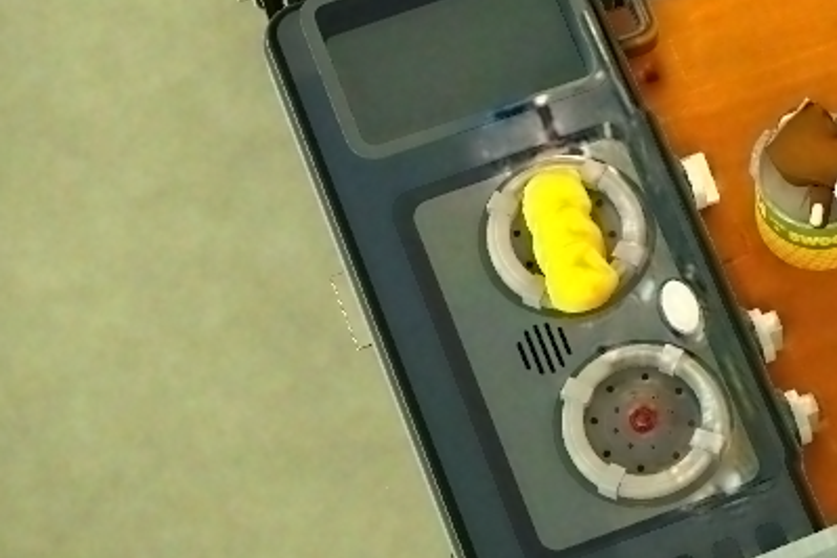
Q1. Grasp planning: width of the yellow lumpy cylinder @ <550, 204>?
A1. about 0.04 m

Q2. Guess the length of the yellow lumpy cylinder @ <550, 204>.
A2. about 0.08 m

